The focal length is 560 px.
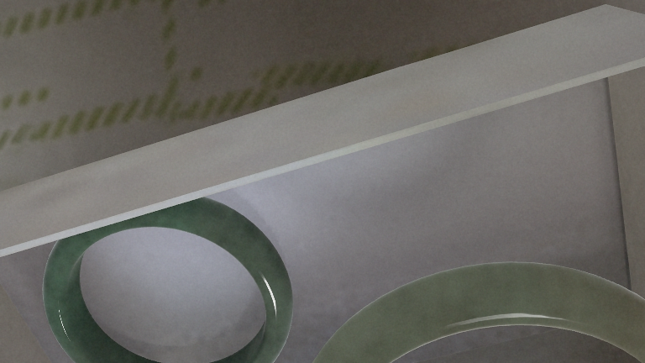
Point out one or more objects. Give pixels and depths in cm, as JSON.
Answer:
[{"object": "pale jade bangle", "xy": [571, 304], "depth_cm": 8.2}]

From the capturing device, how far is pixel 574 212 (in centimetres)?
16.2

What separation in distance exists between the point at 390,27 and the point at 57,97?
0.299 feet

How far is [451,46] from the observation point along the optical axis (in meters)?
0.144

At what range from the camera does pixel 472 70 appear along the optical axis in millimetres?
125

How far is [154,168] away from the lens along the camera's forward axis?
0.134 metres

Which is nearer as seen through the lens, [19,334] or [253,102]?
[253,102]

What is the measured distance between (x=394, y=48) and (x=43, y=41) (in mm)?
91

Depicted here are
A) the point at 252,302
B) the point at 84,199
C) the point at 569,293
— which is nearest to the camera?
the point at 569,293

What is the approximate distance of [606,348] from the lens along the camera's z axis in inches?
6.54

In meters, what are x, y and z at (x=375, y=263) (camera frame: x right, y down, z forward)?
(0.016, 0.025, 0.169)

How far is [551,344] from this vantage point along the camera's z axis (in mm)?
174

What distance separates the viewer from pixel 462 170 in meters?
0.157

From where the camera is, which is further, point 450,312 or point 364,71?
point 364,71

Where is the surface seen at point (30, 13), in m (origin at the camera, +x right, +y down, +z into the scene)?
(-0.074, -0.042, 0.142)

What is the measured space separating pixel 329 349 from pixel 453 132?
0.265ft

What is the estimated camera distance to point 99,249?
0.169 meters
